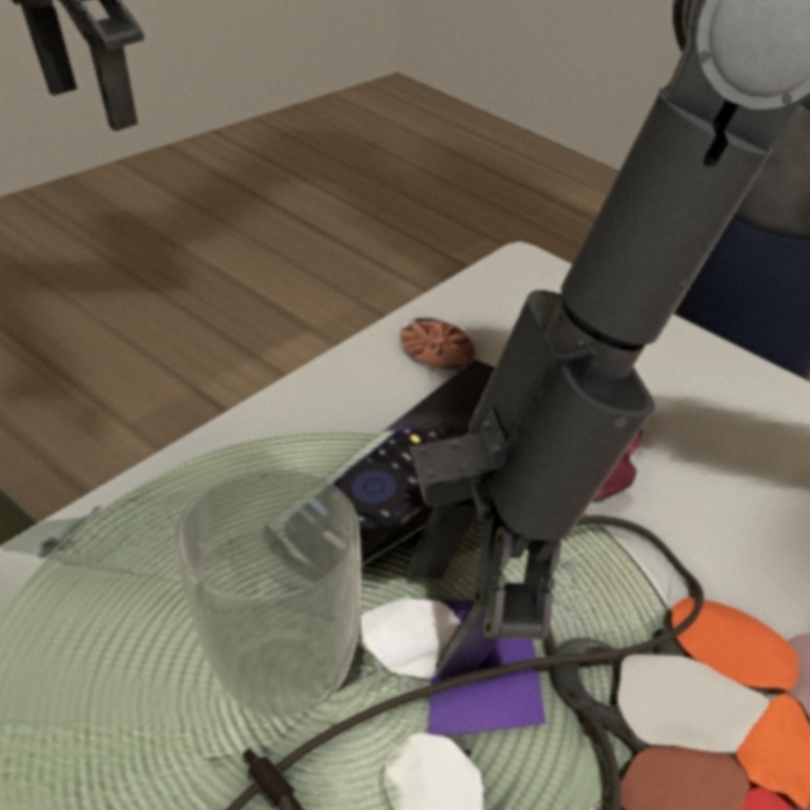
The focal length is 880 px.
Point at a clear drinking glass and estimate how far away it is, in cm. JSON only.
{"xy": [260, 640], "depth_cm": 40.2}
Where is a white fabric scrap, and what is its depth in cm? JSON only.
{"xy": [400, 628], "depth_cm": 50.4}
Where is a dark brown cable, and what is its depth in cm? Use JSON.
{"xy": [260, 774], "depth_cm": 42.9}
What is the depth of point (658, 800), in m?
0.440
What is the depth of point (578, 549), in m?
0.573
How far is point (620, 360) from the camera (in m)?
0.377
